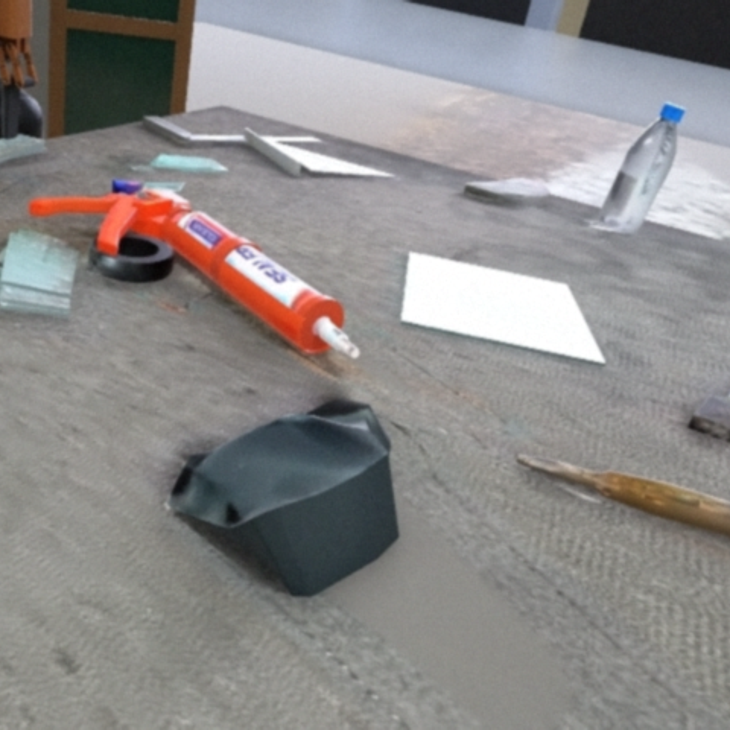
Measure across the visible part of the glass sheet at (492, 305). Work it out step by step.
True span ≈ 20.1 cm
Endpoints: (404, 287), (588, 326)
Apparent span = √((588 − 404)² + (326 − 287)²) = 188 px
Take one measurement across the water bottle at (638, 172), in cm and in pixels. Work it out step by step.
True span ≈ 6.7 cm
Endpoints: (622, 164), (663, 185)
Apparent span = √((663 − 622)² + (185 − 164)²) = 46 px
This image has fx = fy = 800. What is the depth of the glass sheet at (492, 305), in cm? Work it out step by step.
Distance = focal length × true span ÷ apparent span = 800 × 20.1 ÷ 188 = 85.5 cm
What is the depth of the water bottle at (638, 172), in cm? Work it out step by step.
Distance = focal length × true span ÷ apparent span = 800 × 6.7 ÷ 46 = 116.5 cm
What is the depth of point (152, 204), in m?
0.84
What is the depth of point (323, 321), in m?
0.68
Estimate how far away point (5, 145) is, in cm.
103.7
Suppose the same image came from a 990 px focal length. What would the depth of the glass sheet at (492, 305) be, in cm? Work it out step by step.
Distance = focal length × true span ÷ apparent span = 990 × 20.1 ÷ 188 = 105.8 cm
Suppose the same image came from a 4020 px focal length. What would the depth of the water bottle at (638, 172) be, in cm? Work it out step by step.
Distance = focal length × true span ÷ apparent span = 4020 × 6.7 ÷ 46 = 585.5 cm
